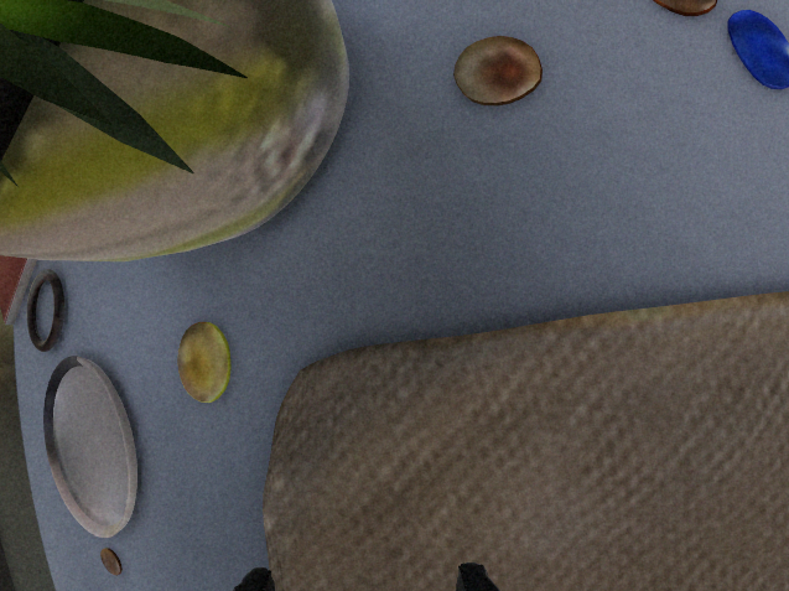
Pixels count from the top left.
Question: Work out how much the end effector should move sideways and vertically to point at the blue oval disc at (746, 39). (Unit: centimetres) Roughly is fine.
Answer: right: 16 centimetres / up: 16 centimetres

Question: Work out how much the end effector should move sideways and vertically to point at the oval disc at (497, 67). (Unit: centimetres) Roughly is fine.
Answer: right: 6 centimetres / up: 13 centimetres

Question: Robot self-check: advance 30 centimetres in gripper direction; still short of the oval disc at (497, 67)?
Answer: no

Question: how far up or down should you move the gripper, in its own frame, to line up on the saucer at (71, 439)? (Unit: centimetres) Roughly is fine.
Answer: down: 11 centimetres

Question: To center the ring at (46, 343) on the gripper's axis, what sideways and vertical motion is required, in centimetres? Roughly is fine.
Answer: left: 27 centimetres / down: 4 centimetres

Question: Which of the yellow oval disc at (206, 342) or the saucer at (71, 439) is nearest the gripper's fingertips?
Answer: the yellow oval disc

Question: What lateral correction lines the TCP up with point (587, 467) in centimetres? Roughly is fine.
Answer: right: 8 centimetres

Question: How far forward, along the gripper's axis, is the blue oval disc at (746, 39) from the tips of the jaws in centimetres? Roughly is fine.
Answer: 10 centimetres

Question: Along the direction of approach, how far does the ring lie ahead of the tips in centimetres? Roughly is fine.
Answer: 24 centimetres

